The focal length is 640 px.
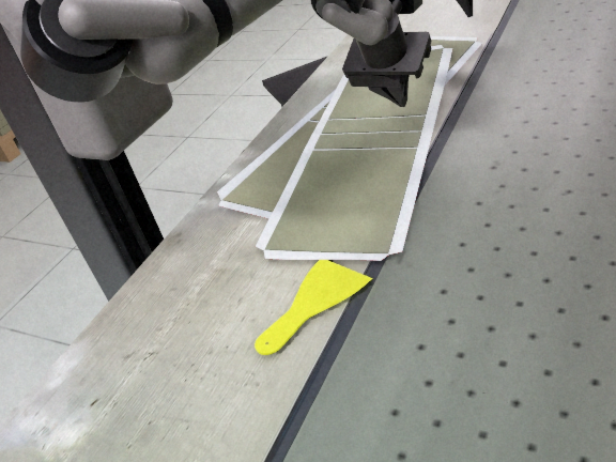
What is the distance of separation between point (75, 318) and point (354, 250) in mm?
1559

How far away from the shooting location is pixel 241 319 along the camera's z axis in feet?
2.381

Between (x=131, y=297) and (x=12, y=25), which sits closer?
(x=12, y=25)

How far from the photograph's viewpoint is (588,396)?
555mm

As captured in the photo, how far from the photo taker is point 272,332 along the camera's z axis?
2.265 ft

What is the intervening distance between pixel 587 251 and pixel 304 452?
375 mm

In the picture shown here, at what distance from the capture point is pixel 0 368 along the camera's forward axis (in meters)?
1.962

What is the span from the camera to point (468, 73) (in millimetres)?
1075

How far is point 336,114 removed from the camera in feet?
3.433

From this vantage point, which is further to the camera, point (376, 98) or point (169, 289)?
point (376, 98)

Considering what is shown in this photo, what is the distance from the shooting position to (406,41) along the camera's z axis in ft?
2.617

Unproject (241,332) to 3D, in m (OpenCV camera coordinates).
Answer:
(-0.074, 0.113, 0.710)

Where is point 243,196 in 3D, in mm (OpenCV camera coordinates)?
(-93, -50, 919)

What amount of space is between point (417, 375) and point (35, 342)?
172.4 centimetres

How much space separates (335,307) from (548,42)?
69.2cm

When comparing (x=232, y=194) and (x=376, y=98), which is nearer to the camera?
(x=232, y=194)

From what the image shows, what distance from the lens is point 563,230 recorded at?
0.726m
